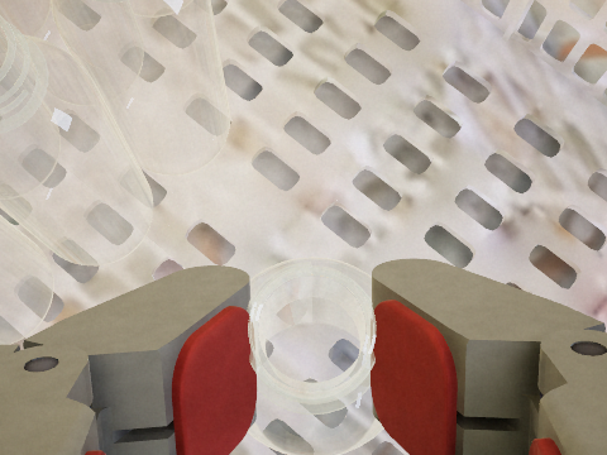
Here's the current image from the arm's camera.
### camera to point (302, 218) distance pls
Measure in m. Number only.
0.397

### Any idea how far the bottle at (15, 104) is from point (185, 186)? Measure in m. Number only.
0.160

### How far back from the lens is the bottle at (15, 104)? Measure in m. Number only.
0.242

